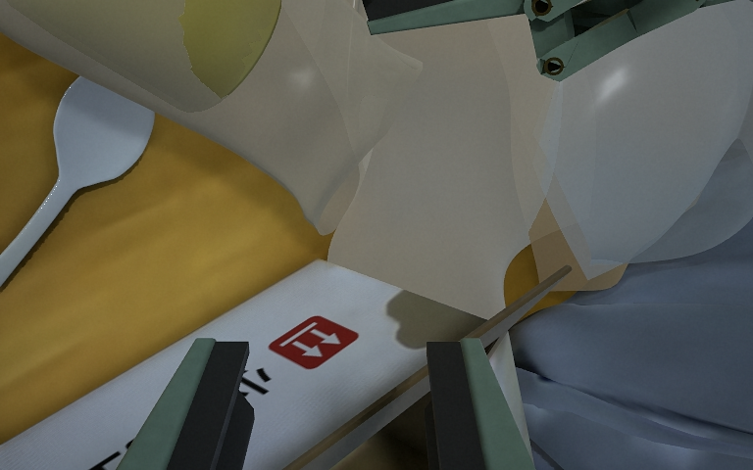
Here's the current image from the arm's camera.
With respect to the fingers, the white spoon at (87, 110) is located on the left.
The side offset from the fingertips to the spot at (214, 223) works out to 3.1 inches left.
Projected onto the approach axis, the distance from the fingertips to the white spoon comes to 7.5 inches.
The distance between the lens and the spot at (68, 302) is 14.0 inches.
The up/down move of the end effector in its own frame that lines it up with the white spoon is 0.7 inches up.
The spot at (214, 223) is at a depth of 15.7 inches.
